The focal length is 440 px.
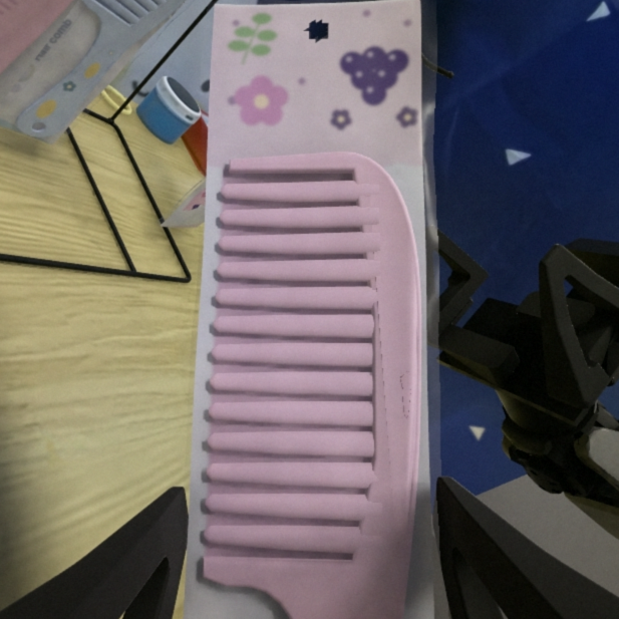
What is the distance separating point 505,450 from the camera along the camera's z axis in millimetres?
339

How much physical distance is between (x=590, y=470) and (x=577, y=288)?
18.1 centimetres

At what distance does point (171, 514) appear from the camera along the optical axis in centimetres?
9.3

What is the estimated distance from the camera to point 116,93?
0.531 meters

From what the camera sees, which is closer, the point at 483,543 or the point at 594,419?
the point at 483,543

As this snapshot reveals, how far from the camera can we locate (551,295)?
0.207 metres

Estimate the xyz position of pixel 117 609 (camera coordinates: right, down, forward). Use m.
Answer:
(-0.031, 0.048, 0.070)

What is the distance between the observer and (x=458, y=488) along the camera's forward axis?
93mm

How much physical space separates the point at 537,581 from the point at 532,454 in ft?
1.091

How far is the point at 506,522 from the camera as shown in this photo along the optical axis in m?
0.078

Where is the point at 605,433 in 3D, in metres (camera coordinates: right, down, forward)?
(0.212, 0.089, 0.315)

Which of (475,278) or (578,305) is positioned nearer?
(578,305)

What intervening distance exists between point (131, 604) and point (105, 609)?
2.5 cm

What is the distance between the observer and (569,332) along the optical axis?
213 mm

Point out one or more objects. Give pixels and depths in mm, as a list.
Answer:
- small blue speaker (177, 108): 537 mm
- pink comb (294, 194): 115 mm
- black wire rack (8, 259): 277 mm

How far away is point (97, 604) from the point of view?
6.4 cm

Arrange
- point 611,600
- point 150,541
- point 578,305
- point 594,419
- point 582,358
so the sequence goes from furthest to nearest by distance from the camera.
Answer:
point 594,419
point 578,305
point 582,358
point 150,541
point 611,600

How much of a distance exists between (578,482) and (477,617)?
11.76 inches
